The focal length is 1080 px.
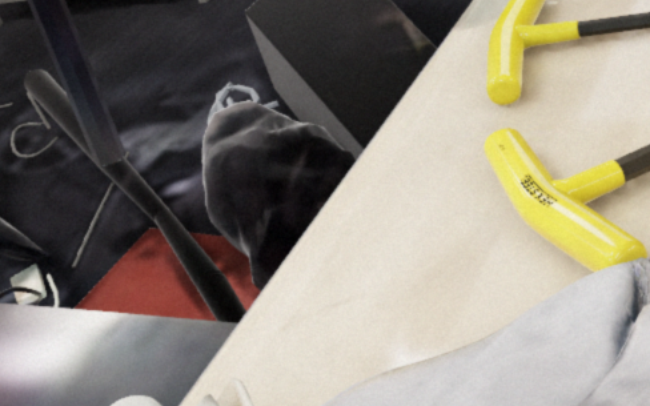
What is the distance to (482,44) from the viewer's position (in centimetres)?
66.5

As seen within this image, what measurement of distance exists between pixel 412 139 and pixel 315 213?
135.5 cm

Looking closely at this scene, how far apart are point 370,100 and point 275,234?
37.0 cm

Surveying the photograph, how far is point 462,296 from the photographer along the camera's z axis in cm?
47.0

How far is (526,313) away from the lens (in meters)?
0.412

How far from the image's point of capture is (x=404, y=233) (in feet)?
1.721

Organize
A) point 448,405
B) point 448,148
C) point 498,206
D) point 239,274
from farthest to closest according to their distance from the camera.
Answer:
1. point 239,274
2. point 448,148
3. point 498,206
4. point 448,405

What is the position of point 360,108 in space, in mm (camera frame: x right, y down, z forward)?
(69, -185, 2097)

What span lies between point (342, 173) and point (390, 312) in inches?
61.96

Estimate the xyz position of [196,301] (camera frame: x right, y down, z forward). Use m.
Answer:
(-0.252, 0.194, 2.135)

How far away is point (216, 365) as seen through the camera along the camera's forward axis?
1.603ft

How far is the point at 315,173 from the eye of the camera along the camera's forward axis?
205.5 centimetres

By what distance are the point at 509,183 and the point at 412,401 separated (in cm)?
14.1

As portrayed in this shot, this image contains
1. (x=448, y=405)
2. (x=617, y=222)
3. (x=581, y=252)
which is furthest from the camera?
(x=617, y=222)

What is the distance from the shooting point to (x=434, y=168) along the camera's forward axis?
0.565 m

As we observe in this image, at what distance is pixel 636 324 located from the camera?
37.2 cm

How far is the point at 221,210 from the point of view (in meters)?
2.094

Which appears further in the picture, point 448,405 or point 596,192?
point 596,192

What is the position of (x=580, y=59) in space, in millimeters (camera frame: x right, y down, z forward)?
(146, -82, 610)

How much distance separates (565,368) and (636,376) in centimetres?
2.8

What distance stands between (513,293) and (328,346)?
0.084m

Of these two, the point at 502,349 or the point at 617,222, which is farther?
the point at 617,222

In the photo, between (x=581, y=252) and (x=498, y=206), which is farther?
(x=498, y=206)
